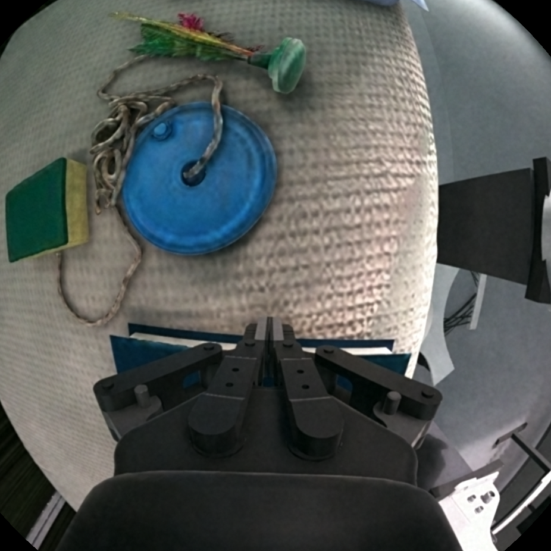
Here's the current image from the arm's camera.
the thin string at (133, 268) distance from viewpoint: 6.1 inches
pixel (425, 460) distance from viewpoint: 12.4 inches
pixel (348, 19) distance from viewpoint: 5.1 inches
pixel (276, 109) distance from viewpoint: 5.7 inches
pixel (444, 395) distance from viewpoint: 42.7 inches
